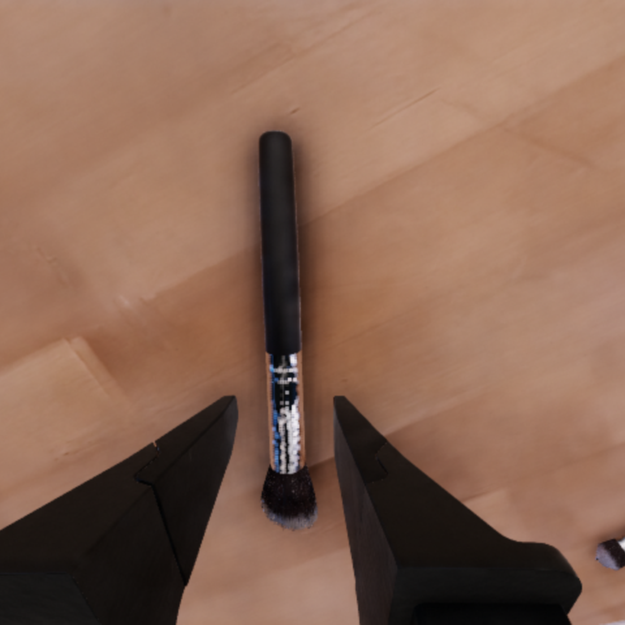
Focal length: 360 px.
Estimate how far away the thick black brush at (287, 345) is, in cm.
12.6
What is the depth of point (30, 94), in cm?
11.3
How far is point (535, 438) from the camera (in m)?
0.150
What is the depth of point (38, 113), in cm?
11.5
